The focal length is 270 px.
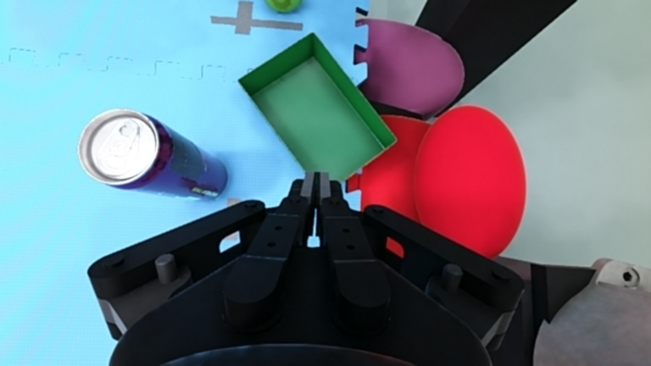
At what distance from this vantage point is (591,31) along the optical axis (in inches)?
32.91

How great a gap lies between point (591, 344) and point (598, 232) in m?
0.77

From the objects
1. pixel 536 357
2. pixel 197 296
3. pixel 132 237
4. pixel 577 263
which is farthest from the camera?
pixel 577 263

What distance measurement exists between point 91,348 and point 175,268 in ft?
1.12

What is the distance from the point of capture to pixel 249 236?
11.0cm

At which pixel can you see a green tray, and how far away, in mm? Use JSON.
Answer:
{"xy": [308, 130], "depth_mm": 337}

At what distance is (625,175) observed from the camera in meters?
0.76

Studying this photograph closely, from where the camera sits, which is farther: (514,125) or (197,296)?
(514,125)

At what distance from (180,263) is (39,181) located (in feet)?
1.24

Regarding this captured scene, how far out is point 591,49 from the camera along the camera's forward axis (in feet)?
2.71

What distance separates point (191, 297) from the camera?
6.7 cm

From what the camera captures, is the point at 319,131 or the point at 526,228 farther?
the point at 526,228

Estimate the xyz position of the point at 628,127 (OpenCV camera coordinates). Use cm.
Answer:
(89.4, -16.4, 78.8)

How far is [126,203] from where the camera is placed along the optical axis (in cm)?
31.9

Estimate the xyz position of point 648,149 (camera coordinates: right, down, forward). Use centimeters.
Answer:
(94.1, -9.8, 77.8)

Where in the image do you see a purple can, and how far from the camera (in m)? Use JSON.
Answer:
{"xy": [158, 170], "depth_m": 0.189}

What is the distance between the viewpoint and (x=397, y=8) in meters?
0.83

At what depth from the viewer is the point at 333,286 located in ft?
0.24

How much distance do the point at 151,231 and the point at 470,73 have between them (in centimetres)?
62.1
